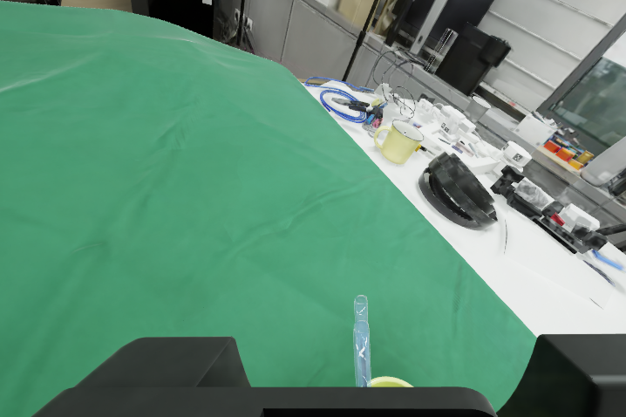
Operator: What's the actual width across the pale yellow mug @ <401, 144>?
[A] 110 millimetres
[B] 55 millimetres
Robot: [A] 110 millimetres
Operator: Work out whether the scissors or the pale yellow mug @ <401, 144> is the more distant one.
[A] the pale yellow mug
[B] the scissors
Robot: [A] the pale yellow mug
